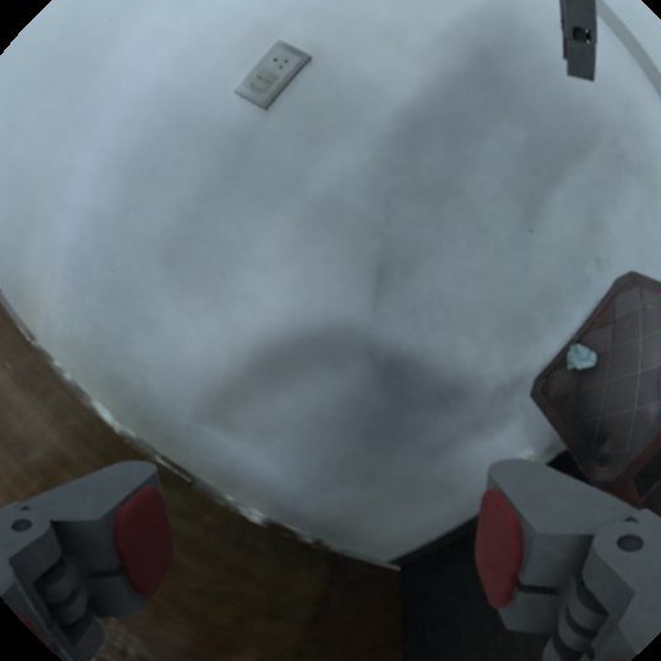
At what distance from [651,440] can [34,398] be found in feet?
4.778

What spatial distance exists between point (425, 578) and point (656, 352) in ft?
3.755

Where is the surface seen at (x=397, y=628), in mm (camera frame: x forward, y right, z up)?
(746, 235, -1156)

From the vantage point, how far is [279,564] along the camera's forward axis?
793mm

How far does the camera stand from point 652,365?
11.12 inches

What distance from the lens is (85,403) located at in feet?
2.515

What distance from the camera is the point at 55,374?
73.9 cm

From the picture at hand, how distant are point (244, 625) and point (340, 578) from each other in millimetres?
427

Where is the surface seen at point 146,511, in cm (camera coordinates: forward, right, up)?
(6.7, -5.5, -5.3)

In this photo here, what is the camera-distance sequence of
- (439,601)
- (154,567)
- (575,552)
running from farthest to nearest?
1. (439,601)
2. (154,567)
3. (575,552)

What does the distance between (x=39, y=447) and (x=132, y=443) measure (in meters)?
0.330

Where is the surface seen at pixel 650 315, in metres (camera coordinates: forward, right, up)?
(0.320, 0.565, 0.025)

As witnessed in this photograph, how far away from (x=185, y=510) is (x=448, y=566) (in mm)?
966

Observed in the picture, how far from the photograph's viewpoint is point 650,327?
1.023 ft

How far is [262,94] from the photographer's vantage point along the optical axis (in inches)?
17.30

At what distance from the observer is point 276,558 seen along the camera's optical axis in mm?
804

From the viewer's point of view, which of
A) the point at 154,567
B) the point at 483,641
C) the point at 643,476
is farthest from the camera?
the point at 483,641

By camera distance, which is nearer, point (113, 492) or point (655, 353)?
point (113, 492)

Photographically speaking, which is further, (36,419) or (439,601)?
(439,601)

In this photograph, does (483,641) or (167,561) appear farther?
(483,641)

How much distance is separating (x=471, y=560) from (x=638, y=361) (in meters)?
0.921

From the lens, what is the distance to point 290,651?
533 millimetres

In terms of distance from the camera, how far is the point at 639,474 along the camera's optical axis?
0.462 metres
